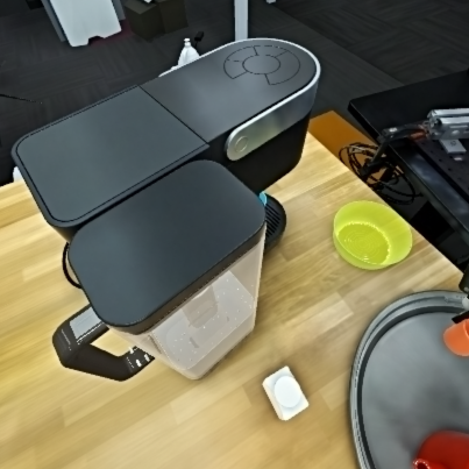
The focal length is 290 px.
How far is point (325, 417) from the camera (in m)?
0.368
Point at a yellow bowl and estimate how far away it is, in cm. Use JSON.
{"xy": [366, 231], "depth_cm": 51.8}
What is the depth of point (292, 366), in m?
0.403
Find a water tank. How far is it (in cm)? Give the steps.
Pixel: (189, 331)
Edges: (77, 371), (258, 289)
Size in the image = √((258 - 77)² + (371 - 289)²) = 199 px
Physical size ≈ 15.3 cm
Depth = focal length · physical size / size in the image = 290 · 15.3 / 199 = 22.3 cm
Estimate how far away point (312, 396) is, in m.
0.382
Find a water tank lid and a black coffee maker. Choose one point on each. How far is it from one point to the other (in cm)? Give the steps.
Water tank lid: pixel (122, 268), depth ≈ 16.9 cm
Black coffee maker: pixel (122, 134), depth ≈ 23.9 cm
Gap across the image ≈ 9.9 cm
Depth gap = 23.9 - 16.9 = 7.0 cm
Total distance = √(gap across the image² + depth gap²) = √(9.9² + 7.0²) = 12.1 cm
